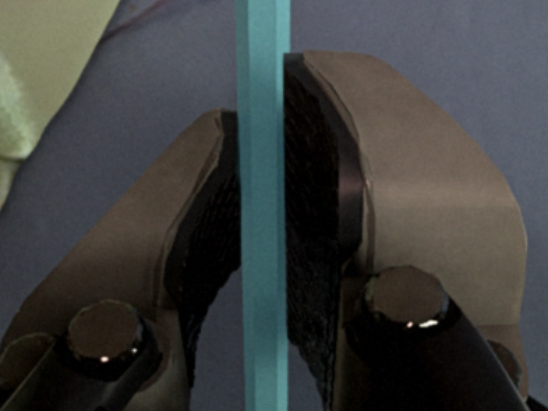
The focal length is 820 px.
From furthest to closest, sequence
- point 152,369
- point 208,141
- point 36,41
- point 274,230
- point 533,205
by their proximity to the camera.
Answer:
point 533,205 → point 36,41 → point 274,230 → point 208,141 → point 152,369

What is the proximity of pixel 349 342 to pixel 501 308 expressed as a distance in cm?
2.1

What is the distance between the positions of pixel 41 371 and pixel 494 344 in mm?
48

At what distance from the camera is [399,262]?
8.8cm

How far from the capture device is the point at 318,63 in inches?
3.77

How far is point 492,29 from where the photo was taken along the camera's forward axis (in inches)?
7.80

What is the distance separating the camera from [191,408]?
0.236 m

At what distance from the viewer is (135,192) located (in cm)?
10.7

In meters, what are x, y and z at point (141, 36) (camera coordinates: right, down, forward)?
(-0.032, -0.041, 0.196)

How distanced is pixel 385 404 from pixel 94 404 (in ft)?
0.098

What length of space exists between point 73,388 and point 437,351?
0.113 feet

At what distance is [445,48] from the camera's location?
199 millimetres

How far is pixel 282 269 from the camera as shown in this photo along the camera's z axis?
13.9 centimetres

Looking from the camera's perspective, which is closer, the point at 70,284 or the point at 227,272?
the point at 70,284

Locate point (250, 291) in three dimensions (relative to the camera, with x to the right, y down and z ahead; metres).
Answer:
(-0.004, 0.015, 0.141)

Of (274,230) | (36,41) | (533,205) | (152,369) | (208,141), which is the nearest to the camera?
(152,369)

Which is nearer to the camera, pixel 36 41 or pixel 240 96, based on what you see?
pixel 240 96

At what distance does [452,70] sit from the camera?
0.201 m

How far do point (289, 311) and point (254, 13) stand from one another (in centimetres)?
4.8

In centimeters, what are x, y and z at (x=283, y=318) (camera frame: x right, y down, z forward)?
(0.2, 2.0, 14.5)

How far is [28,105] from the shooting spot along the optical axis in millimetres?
197

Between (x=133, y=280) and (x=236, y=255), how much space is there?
1.04 inches

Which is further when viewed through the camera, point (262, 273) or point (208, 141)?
point (262, 273)
